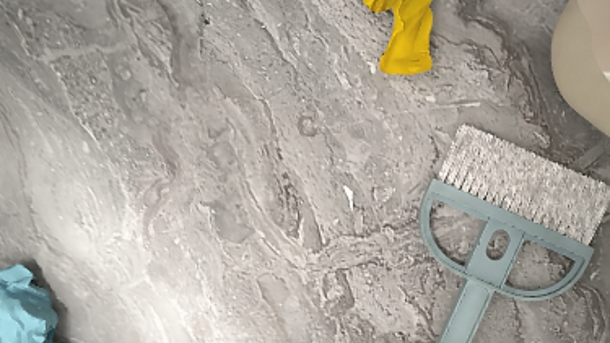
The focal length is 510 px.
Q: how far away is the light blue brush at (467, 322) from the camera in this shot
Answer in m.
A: 0.305m.
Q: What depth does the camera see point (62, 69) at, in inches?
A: 12.6in.
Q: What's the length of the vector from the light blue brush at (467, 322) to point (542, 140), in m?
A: 0.120m.
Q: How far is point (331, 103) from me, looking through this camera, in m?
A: 0.314m.
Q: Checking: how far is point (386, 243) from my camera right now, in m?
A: 0.313m.
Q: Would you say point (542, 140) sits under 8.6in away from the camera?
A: Nope.
